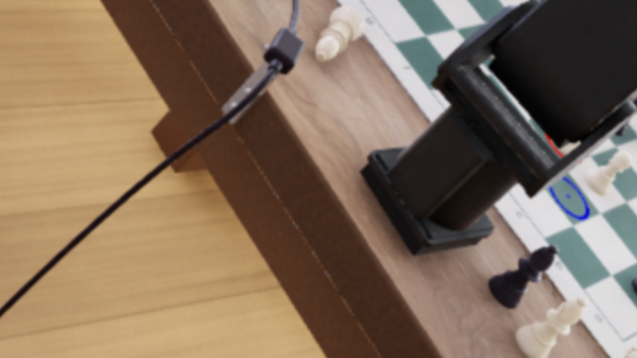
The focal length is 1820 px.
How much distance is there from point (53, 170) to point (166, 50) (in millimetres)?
919

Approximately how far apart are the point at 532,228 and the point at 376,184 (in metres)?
0.13

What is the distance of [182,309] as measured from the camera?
2.03m

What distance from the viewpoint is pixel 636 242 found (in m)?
1.17

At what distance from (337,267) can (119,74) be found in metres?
1.27

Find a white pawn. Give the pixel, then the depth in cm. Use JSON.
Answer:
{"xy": [623, 161], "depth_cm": 116.6}

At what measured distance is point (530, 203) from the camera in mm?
1119

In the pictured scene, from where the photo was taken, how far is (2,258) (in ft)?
6.26

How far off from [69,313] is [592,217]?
887 millimetres

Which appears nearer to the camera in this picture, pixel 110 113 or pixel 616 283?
pixel 616 283

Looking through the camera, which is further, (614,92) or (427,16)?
(427,16)

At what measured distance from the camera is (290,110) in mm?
1026

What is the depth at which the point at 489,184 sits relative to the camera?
988 mm

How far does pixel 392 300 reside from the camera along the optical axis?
3.221 feet

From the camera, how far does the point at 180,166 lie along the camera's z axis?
85.48 inches

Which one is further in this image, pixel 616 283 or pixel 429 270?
pixel 616 283

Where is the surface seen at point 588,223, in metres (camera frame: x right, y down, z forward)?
(0.170, 0.028, 1.148)

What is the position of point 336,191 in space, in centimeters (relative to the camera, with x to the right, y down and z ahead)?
(1.0, 0.7, 100.4)
